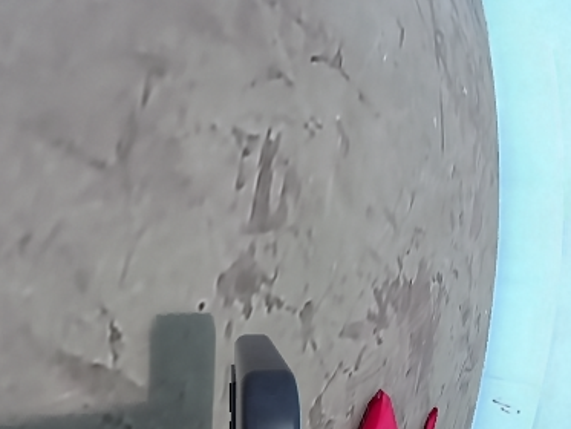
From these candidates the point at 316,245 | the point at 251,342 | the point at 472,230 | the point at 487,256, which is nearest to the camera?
the point at 251,342

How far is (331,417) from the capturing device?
31.2cm

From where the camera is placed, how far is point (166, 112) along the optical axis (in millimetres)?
196

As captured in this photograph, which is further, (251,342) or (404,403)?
(404,403)

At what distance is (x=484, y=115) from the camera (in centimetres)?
71.6

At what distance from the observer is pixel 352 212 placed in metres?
0.328

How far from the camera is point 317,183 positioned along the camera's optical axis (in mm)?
291

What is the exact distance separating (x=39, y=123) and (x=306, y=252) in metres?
0.188

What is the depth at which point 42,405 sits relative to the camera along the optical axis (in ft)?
0.465

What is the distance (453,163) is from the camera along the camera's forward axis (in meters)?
0.541

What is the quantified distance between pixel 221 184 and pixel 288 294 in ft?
0.291

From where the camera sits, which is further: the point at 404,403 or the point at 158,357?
the point at 404,403

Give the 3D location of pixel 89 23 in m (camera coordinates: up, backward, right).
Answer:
(0.090, -0.163, -0.086)

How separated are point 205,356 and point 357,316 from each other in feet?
0.527

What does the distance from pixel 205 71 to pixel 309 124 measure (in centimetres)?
9.3

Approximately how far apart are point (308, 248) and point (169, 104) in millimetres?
137

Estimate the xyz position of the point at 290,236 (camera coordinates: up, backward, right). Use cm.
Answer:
(-1.4, -26.7, 0.3)

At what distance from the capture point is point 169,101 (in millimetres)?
197

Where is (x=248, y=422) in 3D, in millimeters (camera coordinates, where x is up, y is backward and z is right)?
(-42, -77, -7)

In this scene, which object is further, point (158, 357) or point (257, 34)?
point (257, 34)

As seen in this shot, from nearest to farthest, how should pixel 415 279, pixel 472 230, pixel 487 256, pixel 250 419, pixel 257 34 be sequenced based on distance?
pixel 250 419 → pixel 257 34 → pixel 415 279 → pixel 472 230 → pixel 487 256

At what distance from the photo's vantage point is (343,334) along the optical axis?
1.049ft

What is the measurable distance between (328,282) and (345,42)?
7.75 inches
